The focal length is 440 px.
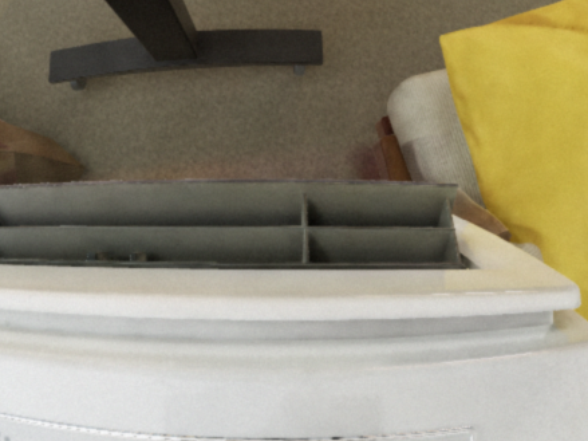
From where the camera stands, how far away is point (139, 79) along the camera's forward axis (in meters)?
0.937

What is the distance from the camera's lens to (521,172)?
0.420 m

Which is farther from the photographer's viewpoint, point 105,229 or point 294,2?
point 294,2

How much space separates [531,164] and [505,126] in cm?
4.7

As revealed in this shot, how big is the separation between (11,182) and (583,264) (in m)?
0.873

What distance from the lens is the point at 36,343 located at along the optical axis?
14.8 cm

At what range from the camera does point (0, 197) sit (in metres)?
0.217

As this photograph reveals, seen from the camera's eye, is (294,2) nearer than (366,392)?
No

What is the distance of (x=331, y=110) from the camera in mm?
960

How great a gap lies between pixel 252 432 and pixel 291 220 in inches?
4.78

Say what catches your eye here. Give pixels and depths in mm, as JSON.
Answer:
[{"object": "yellow pillow", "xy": [585, 150], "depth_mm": 391}]

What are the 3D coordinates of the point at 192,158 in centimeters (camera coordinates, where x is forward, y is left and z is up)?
(94.9, 22.4, 13.8)

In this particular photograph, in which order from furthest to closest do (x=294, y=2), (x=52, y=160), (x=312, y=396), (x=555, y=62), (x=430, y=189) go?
(x=294, y=2), (x=52, y=160), (x=555, y=62), (x=430, y=189), (x=312, y=396)

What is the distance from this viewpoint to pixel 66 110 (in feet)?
3.051

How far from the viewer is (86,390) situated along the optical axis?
138mm

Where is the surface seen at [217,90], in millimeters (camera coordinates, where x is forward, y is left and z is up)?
(947, 169, 293)

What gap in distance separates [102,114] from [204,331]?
0.921 meters

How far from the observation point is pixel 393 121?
0.616 meters
